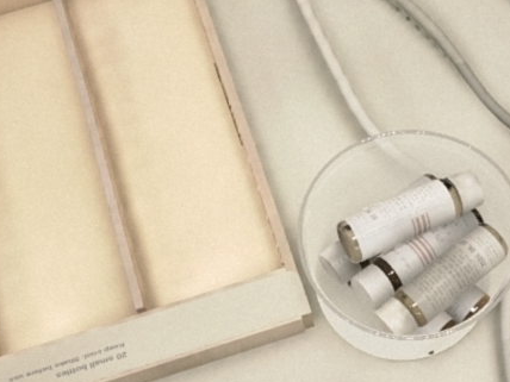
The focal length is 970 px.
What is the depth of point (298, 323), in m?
0.530
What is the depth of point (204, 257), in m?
0.569
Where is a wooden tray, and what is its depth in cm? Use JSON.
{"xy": [100, 281], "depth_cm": 56.7}
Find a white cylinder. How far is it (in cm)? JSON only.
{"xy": [421, 301], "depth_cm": 49.6}
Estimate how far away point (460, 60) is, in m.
0.604
